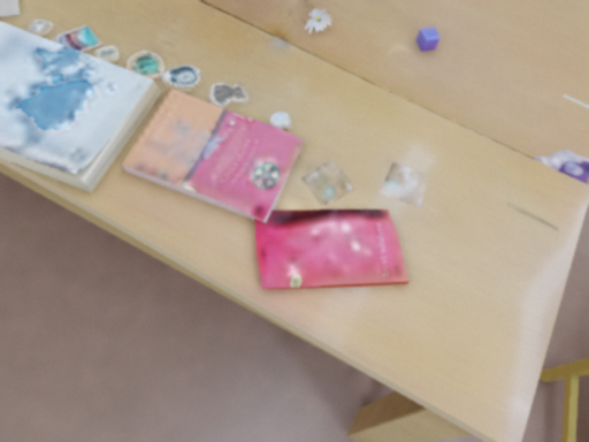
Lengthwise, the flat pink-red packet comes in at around 20.7 cm.
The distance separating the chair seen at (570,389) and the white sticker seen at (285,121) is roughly 102.0 cm.
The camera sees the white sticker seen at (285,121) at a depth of 81.8 cm.
